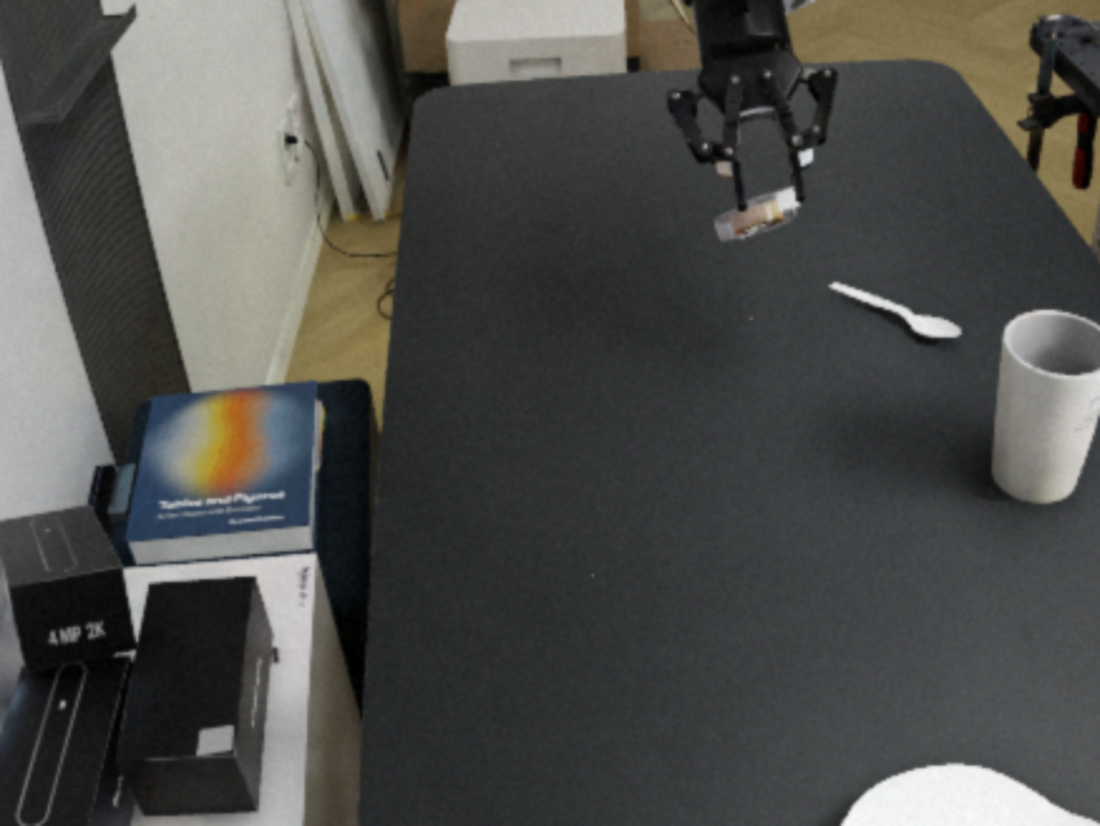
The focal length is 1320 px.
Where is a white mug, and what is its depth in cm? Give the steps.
Location: (1050, 419)
Edge pixels: (1004, 490), (1078, 317)
Size in pixels = sqrt((1078 - 1004)^2 + (490 - 317)^2) = 188 px
Physical size: about 14.4 cm
Distance from the camera = focal length * physical size / size in pixels = 1320 * 14.4 / 188 = 101.1 cm
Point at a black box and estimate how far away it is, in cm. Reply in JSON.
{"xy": [187, 754], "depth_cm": 93.4}
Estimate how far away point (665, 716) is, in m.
0.822
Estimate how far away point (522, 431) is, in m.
1.063
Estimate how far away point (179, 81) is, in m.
1.838
